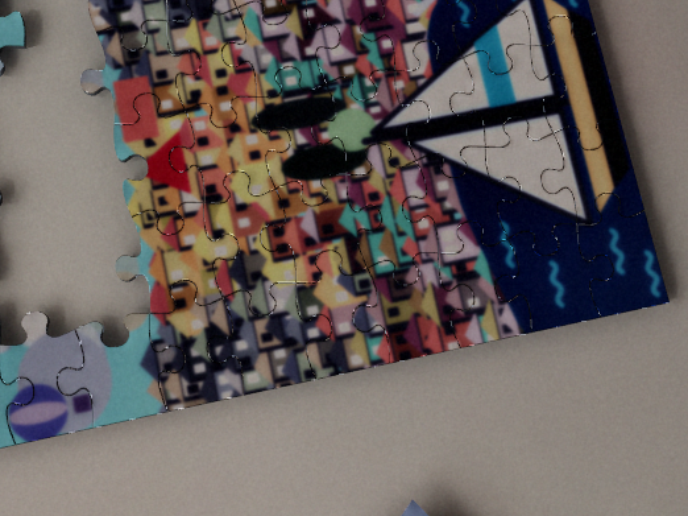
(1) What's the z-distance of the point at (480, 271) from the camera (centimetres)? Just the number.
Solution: 24.8
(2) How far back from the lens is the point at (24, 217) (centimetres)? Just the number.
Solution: 24.6
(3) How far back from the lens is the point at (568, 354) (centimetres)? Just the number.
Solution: 24.9
